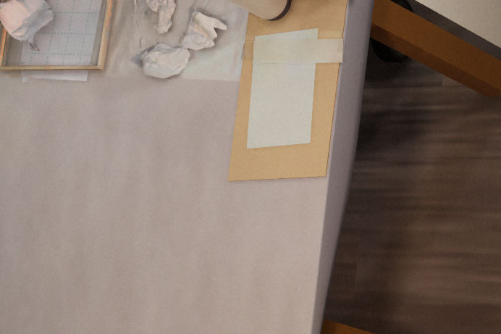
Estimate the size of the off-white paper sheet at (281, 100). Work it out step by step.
Actual span ≈ 18.2 cm
Edge pixels: (278, 146), (284, 63)
Span in the image = √((284 - 278)² + (146 - 63)²) = 83 px
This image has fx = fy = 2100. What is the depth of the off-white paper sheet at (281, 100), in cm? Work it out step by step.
Distance = focal length · actual span / span in the image = 2100 · 18.2 / 83 = 460.5 cm
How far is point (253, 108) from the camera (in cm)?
451.7
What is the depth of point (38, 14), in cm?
490.5
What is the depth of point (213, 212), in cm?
453.4
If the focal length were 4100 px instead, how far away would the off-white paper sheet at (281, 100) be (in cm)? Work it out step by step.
Distance = focal length · actual span / span in the image = 4100 · 18.2 / 83 = 899.0 cm
